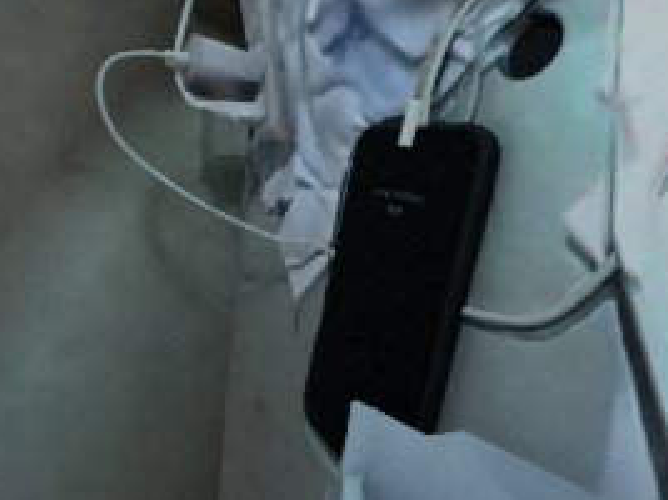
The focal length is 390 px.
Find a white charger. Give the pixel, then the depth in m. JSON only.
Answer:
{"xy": [218, 68], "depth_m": 0.235}

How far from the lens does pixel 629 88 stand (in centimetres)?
10.7

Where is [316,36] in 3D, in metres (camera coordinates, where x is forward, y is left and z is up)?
(0.186, 0.007, 0.104)

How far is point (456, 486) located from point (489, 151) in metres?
0.110

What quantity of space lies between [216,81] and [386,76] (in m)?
0.114

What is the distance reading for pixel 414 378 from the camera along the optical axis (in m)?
0.160

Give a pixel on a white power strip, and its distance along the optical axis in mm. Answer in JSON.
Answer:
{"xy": [261, 23], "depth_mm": 245}

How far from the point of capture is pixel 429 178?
15.9cm

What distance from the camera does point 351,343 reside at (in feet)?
0.636

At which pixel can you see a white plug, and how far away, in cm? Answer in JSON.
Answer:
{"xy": [221, 108], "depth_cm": 24.0}

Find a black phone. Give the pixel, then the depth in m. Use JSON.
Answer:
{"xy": [386, 271], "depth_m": 0.177}

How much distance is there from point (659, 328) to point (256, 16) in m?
0.265

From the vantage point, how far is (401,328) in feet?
0.548

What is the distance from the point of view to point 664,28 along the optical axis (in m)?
0.101

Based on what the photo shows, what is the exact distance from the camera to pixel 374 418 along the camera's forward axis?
0.146m

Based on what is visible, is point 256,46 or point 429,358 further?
point 256,46

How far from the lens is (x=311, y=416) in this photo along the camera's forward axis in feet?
0.716

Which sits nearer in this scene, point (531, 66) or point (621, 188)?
point (621, 188)

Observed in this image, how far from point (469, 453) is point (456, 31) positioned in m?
0.155

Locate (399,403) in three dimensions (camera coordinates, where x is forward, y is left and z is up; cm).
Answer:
(16.6, -2.9, -6.3)

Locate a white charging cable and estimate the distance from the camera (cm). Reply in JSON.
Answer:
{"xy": [421, 111], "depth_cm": 16.5}

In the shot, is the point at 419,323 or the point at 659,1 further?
the point at 419,323
